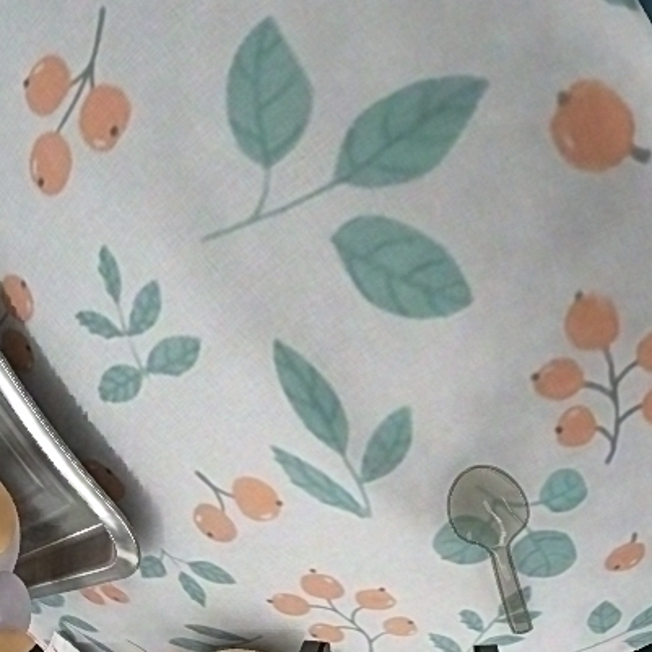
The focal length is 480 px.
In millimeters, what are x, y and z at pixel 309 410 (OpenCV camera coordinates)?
(-6, 30, 168)

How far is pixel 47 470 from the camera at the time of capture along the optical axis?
203 millimetres

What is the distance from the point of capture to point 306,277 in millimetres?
150

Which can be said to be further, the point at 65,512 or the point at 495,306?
the point at 65,512

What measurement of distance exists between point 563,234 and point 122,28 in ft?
0.509

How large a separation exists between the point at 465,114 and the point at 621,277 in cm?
7.0

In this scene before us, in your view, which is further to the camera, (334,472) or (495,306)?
(334,472)

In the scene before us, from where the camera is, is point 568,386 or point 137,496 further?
point 137,496

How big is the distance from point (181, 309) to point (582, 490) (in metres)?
0.168

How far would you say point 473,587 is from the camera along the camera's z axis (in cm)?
19.2

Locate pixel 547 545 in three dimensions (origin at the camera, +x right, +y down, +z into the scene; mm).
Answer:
(95, 95, 176)

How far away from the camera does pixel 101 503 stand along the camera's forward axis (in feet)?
0.592

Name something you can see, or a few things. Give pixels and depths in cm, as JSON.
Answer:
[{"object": "grey spoon", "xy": [483, 512], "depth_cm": 17.2}]

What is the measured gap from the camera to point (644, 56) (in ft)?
0.313

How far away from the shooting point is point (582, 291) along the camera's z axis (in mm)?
135

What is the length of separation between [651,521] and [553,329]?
4.39 inches

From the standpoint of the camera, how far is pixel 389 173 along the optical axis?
134 mm

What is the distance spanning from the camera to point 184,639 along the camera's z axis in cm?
25.4
